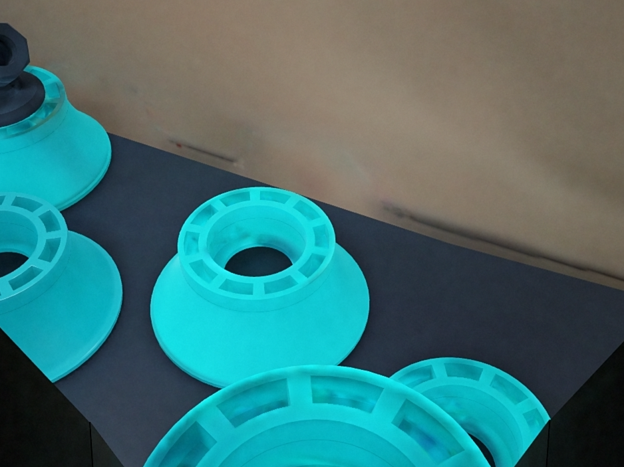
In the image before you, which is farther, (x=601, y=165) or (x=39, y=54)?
(x=39, y=54)

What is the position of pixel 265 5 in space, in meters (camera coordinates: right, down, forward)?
(-0.014, -0.069, 0.242)

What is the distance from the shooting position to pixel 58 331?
8.37 inches

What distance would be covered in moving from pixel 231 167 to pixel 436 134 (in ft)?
0.274

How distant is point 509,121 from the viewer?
230mm

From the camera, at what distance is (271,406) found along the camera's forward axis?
10.1 cm

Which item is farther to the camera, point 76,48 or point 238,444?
point 76,48

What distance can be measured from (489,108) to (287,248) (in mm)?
71

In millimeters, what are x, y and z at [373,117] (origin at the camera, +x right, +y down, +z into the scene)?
(19, -36, 251)

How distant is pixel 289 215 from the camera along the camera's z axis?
0.222m

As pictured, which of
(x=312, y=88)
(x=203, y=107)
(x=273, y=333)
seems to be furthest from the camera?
(x=203, y=107)

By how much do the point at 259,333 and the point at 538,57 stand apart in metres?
0.105

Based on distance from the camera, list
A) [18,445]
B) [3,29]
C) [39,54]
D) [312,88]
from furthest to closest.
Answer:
[39,54] > [312,88] > [3,29] > [18,445]

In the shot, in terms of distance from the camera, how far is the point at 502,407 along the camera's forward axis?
0.179 metres

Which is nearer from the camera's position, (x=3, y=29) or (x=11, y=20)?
(x=3, y=29)

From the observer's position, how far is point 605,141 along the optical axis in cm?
22.1

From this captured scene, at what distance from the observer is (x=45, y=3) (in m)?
0.283

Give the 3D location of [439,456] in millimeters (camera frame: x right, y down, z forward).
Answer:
(15, 27, 96)

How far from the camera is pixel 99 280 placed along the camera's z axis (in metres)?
0.228

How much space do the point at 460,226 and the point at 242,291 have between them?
9.0 cm

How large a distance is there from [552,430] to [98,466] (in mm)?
42

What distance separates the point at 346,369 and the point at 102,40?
216 mm

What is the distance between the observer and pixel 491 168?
243 millimetres
